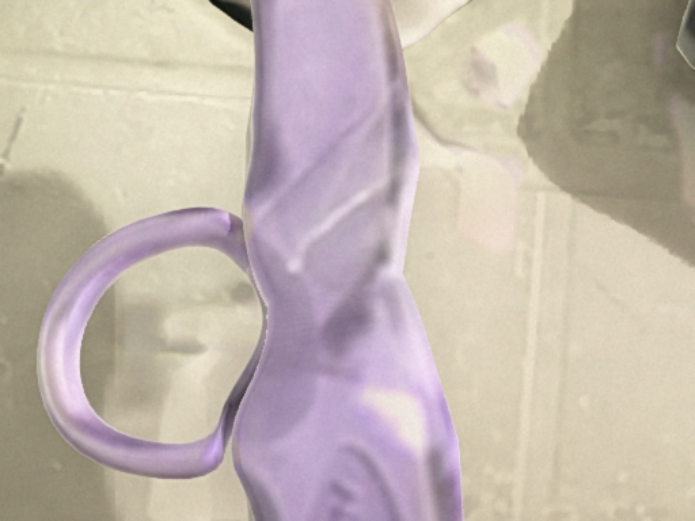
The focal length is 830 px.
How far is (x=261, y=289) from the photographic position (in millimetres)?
107

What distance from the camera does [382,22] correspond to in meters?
0.110

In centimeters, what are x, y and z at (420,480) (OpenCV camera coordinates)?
(0.8, 2.6, 9.6)

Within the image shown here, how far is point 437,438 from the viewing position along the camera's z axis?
9.7 cm

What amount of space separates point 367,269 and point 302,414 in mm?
19

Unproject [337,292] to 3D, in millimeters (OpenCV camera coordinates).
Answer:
(-1, 4, 101)

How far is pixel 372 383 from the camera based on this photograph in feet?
0.322

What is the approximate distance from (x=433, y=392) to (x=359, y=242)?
2.0cm

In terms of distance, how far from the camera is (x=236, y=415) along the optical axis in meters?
0.103

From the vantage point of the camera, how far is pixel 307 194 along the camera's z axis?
0.105 m

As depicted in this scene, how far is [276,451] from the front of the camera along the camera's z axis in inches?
3.91

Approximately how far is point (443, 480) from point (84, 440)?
0.044 metres

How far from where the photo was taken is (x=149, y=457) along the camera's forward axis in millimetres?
101
